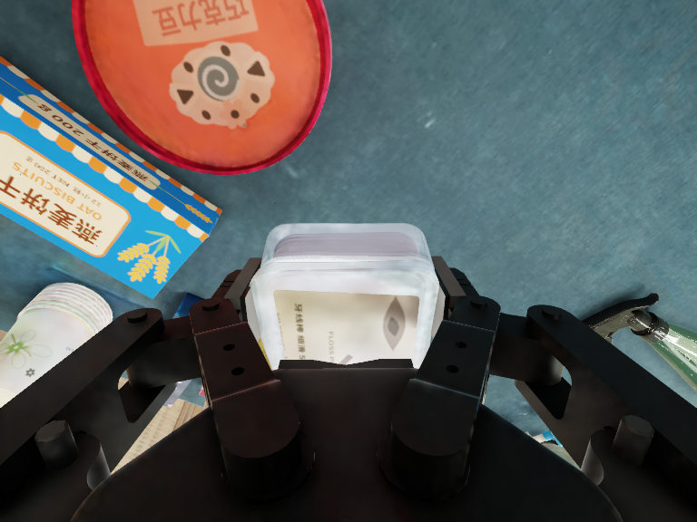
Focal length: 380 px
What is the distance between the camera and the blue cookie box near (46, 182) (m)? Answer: Somewhere near 0.287 m.
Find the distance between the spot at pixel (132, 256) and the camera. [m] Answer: 0.327 m, roughly.
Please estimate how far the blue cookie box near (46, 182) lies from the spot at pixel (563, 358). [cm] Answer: That's roughly 34.9 cm.
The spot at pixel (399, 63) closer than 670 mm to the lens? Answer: Yes.
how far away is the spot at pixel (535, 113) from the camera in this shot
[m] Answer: Maybe 0.306 m.
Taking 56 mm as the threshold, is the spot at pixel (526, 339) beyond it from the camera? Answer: Yes.
